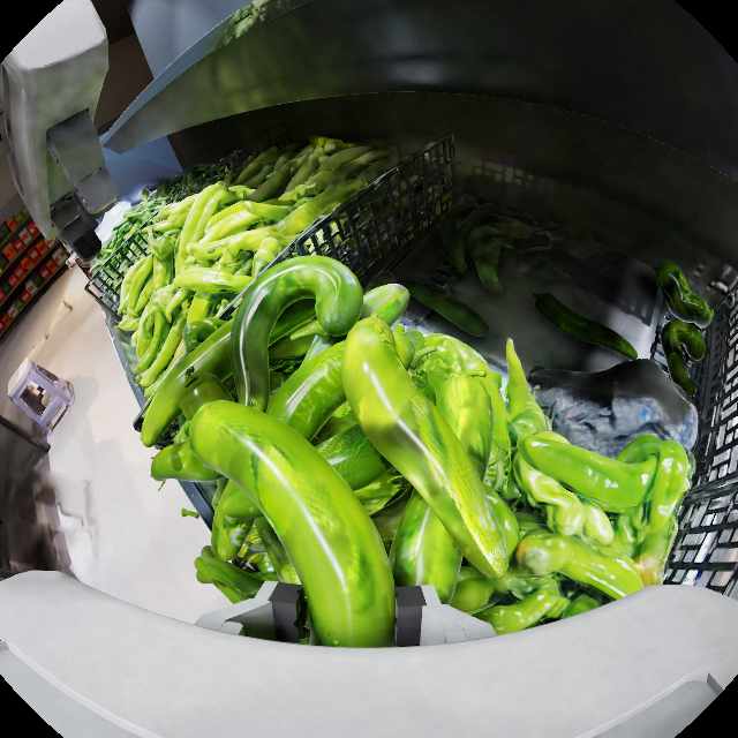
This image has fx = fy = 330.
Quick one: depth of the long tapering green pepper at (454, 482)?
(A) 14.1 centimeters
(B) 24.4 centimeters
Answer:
(A) 14.1 centimeters
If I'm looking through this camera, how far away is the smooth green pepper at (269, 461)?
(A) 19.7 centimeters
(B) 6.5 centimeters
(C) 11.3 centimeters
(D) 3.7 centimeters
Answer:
(C) 11.3 centimeters
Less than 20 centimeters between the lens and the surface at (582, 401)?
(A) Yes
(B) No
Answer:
(B) No
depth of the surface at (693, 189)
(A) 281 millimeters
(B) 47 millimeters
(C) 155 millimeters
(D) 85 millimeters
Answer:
(A) 281 millimeters
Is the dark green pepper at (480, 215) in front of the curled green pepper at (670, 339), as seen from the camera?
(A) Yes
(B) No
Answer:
(B) No
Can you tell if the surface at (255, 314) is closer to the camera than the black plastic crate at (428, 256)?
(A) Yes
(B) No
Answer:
(A) Yes
